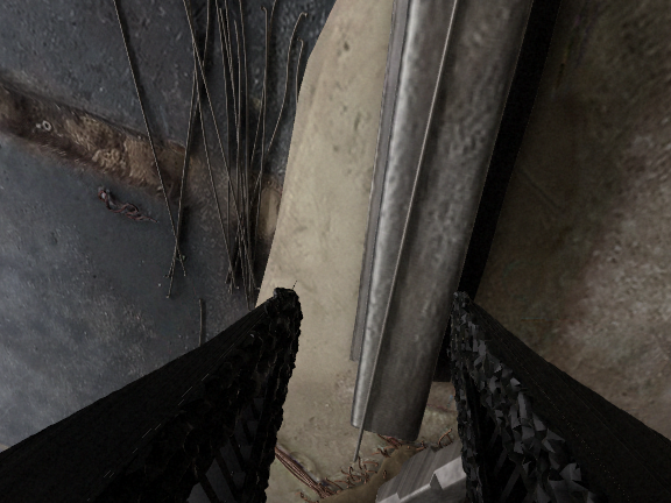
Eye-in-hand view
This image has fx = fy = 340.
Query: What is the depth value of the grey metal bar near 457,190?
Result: Approx. 112 mm
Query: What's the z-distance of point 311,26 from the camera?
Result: Approx. 258 mm
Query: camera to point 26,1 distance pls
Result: Approx. 307 mm
